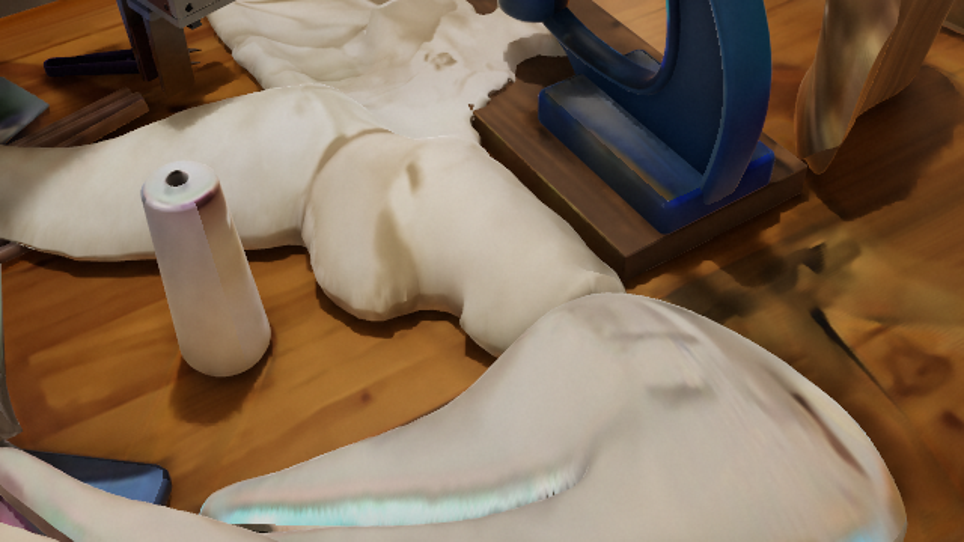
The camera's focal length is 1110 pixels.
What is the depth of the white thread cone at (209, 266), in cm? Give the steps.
Real size ≈ 4.1 cm
Edges: (162, 279), (246, 257)
Apparent size = √((246 - 162)² + (279 - 257)²) = 87 px
Depth = focal length · real size / apparent size = 1110 · 4.1 / 87 = 52.3 cm
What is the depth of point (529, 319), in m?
0.567
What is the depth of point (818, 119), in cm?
63.8
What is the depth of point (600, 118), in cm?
65.3
